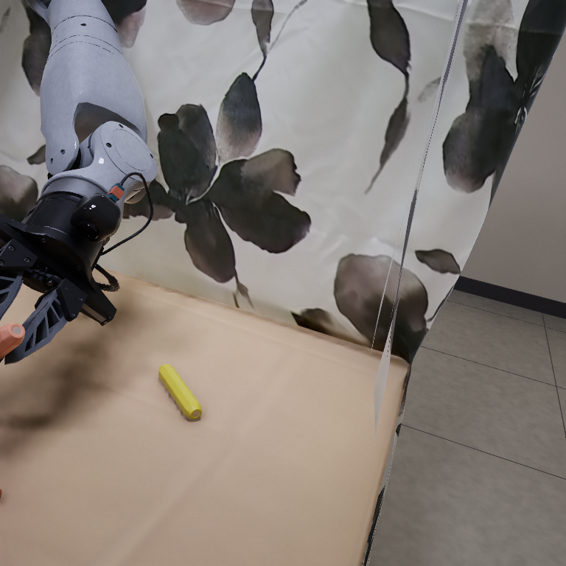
Please tell me the depth of the spot at (137, 127) as seen from the camera. (Unit: cm) Just the number.
=> 65.4
Determine whether the spot at (195, 332) or the yellow straight stick near (164, 371) is closer to the camera.
=> yellow straight stick near (164, 371)
Kindly provide the distance between the yellow straight stick near (164, 371) and the spot at (29, 432). (Unit: cm) Just the number.
=> 14.4
dist the spot at (455, 418) to the spot at (492, 446), in cm? Just the number.
=> 15.5
How much is the distance from the spot at (137, 127) to the spot at (420, 376), in cm? Just the number.
=> 174.6
